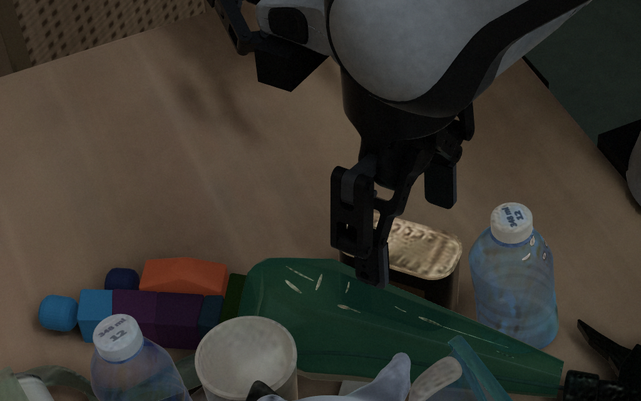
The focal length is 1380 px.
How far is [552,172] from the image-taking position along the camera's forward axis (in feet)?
3.999

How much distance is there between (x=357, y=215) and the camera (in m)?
0.843

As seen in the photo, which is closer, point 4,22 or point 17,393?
point 17,393

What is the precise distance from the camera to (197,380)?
1072mm

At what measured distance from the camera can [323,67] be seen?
1.345m

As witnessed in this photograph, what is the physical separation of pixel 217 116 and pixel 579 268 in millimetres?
380

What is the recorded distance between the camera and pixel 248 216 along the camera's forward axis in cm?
121.2

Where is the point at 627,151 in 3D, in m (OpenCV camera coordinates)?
(0.270, -0.043, 1.209)

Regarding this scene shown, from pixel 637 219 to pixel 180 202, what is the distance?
1.312 feet

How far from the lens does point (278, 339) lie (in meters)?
1.029

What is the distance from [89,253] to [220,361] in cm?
22.2

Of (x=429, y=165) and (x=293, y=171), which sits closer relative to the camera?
(x=429, y=165)

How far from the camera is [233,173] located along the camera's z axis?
1.252 meters

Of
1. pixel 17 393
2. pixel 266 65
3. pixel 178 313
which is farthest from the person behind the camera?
pixel 178 313

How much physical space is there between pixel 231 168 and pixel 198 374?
302 millimetres

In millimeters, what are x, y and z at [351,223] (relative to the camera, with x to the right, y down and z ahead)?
(19, 14, 849)

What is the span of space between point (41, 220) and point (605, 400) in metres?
0.524

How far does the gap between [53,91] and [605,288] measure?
0.575 m

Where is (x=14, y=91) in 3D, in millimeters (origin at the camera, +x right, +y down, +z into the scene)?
(-302, -107, 1358)

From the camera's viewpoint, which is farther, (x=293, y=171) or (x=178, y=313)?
(x=293, y=171)

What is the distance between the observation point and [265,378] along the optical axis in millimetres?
1023

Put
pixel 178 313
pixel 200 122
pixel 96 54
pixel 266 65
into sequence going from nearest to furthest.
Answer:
1. pixel 266 65
2. pixel 178 313
3. pixel 200 122
4. pixel 96 54

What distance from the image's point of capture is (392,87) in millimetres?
662
